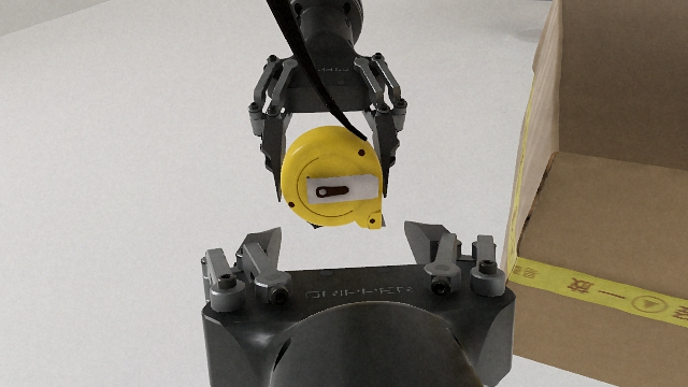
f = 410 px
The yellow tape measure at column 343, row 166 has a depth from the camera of 9 inches.
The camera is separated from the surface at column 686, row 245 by 7 inches.
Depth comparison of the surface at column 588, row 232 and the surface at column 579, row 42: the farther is the surface at column 579, row 42.
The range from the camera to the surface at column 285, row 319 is 4 inches.
